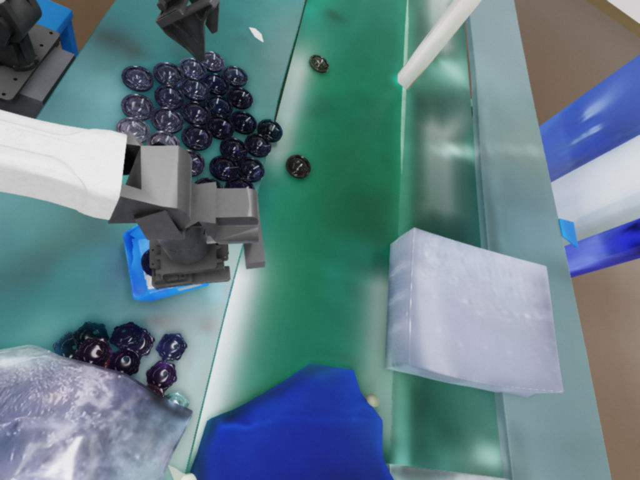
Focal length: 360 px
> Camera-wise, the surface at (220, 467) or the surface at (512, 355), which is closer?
The surface at (220, 467), it seems.
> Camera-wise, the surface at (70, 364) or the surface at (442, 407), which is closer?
The surface at (70, 364), it seems.
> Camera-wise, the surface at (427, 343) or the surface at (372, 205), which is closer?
The surface at (427, 343), it seems.
